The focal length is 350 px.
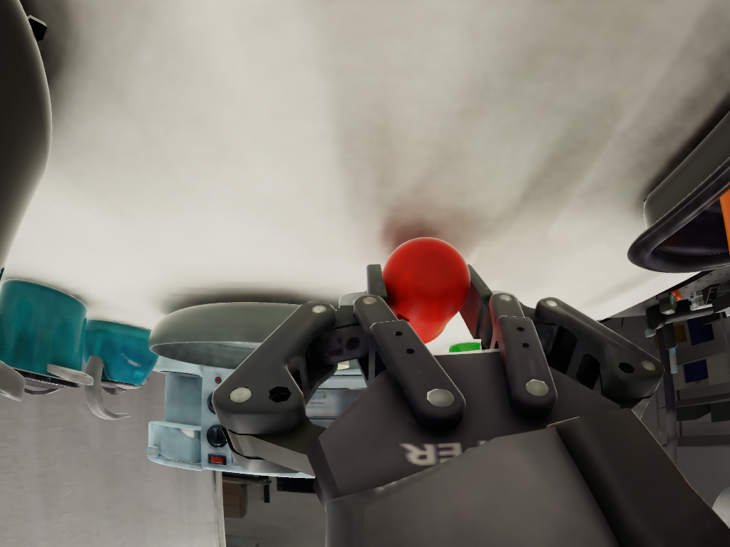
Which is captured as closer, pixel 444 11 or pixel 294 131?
pixel 444 11

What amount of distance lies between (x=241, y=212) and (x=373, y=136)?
0.233 ft

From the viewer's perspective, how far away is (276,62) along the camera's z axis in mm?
74

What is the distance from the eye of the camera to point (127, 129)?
0.287 ft

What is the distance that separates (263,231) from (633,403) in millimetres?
165

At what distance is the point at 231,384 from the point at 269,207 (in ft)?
0.268

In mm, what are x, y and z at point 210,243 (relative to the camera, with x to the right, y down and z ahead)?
(-81, -16, 168)

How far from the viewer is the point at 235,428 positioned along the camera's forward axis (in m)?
0.076

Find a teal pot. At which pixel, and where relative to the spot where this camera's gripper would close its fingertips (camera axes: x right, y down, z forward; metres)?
(38, 345), offset (-0.314, 0.060, 0.028)

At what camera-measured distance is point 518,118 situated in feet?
0.304

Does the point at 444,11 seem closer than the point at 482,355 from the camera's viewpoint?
Yes

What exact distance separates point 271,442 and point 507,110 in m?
0.113

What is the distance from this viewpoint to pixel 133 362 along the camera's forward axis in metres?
0.361

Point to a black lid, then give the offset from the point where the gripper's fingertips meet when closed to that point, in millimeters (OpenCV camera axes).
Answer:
(40, 380), offset (-309, 89, 21)

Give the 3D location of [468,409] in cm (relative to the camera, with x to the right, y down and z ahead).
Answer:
(2.5, 3.3, 7.7)

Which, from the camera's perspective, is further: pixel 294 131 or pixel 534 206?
pixel 534 206

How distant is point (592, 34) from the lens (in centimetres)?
6.0

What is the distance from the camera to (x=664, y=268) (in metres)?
0.138

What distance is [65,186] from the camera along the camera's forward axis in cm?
10.8
